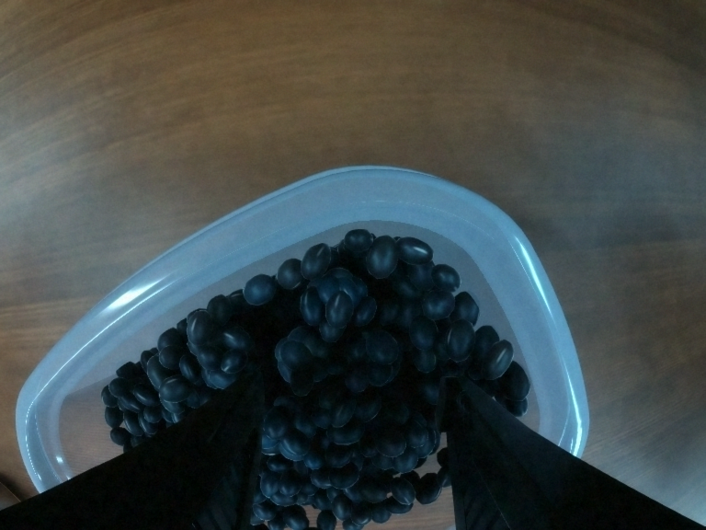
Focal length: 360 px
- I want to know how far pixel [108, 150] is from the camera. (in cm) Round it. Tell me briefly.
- About 13 centimeters from the camera.
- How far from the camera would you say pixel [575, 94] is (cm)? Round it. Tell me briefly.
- Roughly 14 centimeters.
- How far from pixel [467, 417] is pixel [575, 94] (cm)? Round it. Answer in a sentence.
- The distance is about 16 centimeters.
